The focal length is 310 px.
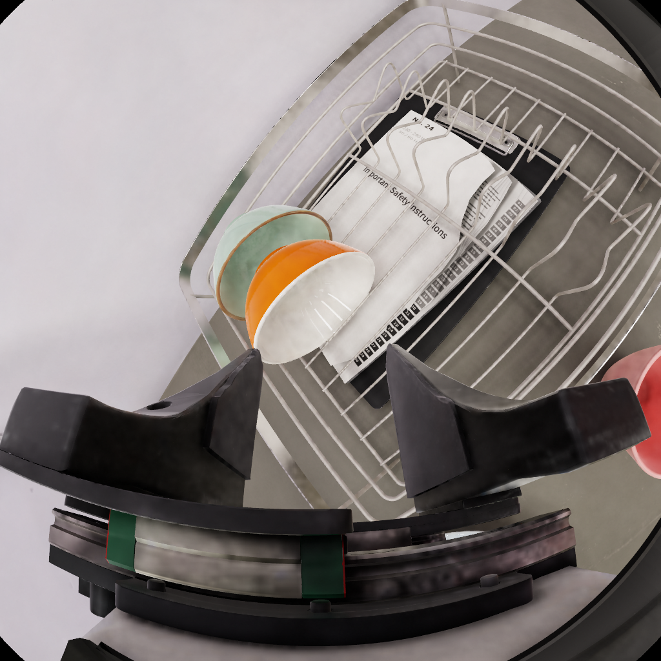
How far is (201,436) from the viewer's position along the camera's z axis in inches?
3.07

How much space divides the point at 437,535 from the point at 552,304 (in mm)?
219

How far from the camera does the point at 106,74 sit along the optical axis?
134mm

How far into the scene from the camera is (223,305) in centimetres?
25.2

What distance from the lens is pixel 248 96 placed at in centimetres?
22.3

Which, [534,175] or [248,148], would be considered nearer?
[534,175]

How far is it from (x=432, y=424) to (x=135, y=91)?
0.30 m

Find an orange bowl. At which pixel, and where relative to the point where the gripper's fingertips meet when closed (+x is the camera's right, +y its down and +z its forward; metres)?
(317, 305), offset (-0.008, -0.030, 0.153)

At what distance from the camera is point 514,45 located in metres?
0.16

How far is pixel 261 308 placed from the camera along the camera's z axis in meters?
0.20

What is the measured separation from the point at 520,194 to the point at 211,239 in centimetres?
33.0

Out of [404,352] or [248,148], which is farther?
[248,148]

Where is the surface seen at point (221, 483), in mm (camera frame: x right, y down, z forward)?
(-36, 51, 90)

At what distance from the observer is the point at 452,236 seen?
0.25 meters

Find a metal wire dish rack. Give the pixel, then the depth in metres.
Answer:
[293, 113], 0.241 metres

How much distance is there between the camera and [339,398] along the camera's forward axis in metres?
0.32

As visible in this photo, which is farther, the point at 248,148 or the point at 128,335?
the point at 128,335

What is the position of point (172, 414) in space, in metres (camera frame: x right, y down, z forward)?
(-0.037, 0.020, 0.065)

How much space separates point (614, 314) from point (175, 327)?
51.3 centimetres
